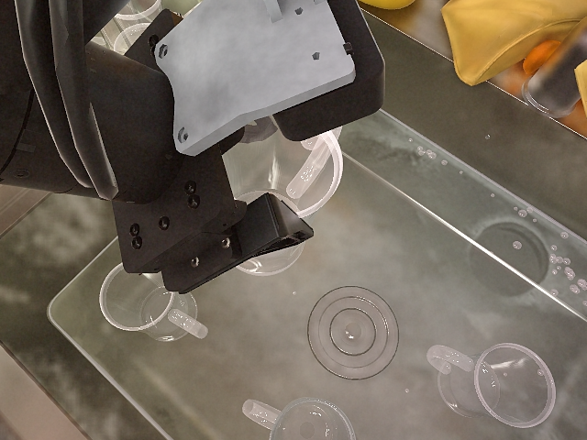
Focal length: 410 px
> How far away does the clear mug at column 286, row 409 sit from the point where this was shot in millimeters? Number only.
359
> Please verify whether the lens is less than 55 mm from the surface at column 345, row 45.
no
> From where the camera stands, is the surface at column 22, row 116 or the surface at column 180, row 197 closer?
surface at column 22, row 116
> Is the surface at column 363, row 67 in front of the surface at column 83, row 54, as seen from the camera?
no
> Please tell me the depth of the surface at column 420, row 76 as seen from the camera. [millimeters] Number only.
418
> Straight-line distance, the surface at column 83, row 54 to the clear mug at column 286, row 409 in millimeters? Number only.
354
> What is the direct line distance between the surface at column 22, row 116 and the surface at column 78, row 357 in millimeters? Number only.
327
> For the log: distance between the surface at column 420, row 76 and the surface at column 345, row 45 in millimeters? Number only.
320
